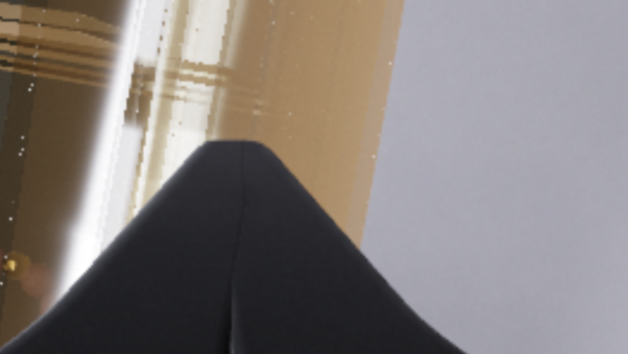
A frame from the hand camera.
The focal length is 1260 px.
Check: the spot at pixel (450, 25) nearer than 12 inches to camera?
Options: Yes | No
Yes
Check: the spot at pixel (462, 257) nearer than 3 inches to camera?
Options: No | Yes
No
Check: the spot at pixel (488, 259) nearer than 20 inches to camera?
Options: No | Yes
Yes
